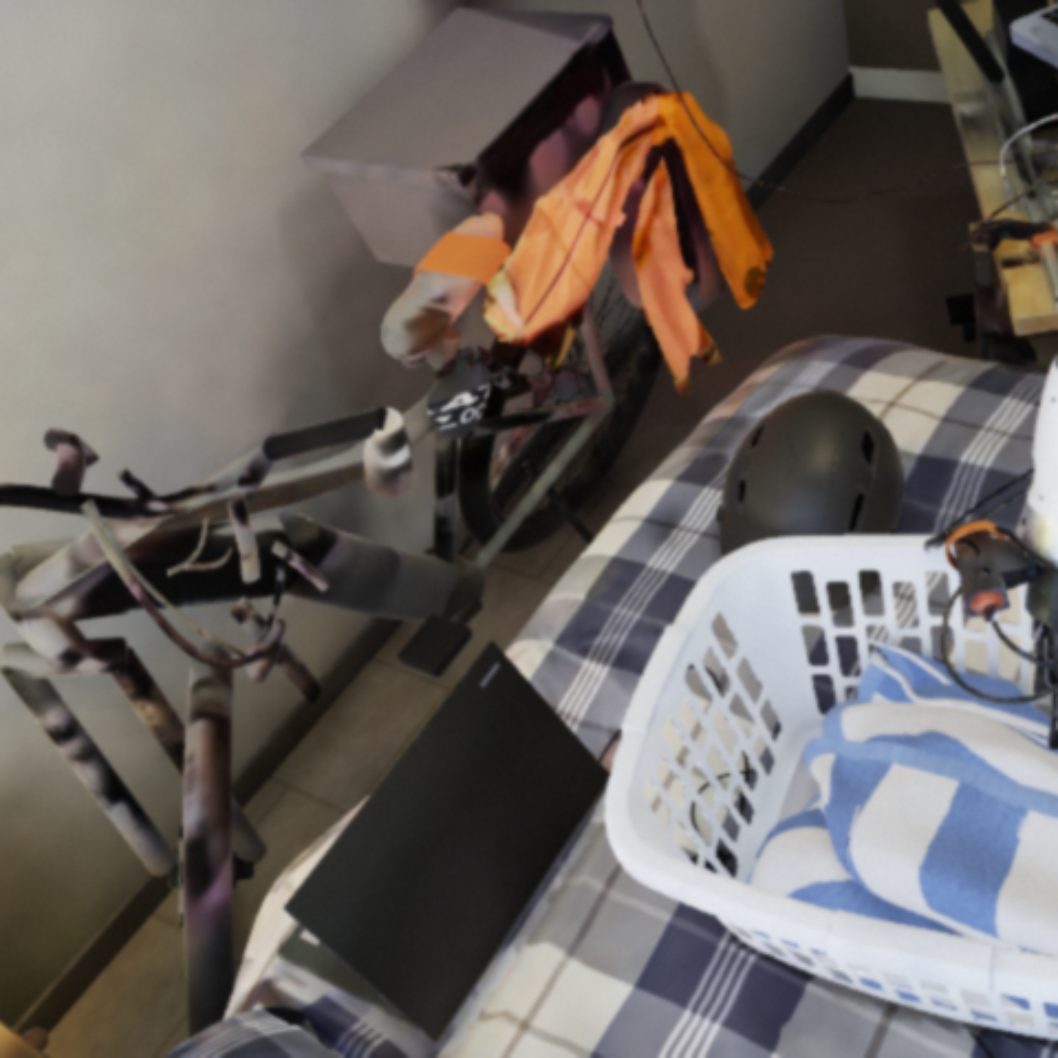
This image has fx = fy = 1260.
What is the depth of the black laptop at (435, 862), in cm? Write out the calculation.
True size ≈ 35.7 cm
Opposite edges: (348, 993), (544, 700)
Size in pixels = √((544 − 348)² + (993 − 700)²) = 353 px
Distance from the camera = focal length × true size ÷ size in pixels = 1260 × 35.7 ÷ 353 = 127.4 cm
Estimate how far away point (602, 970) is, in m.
1.254
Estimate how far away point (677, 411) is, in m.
2.884
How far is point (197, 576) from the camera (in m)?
1.673
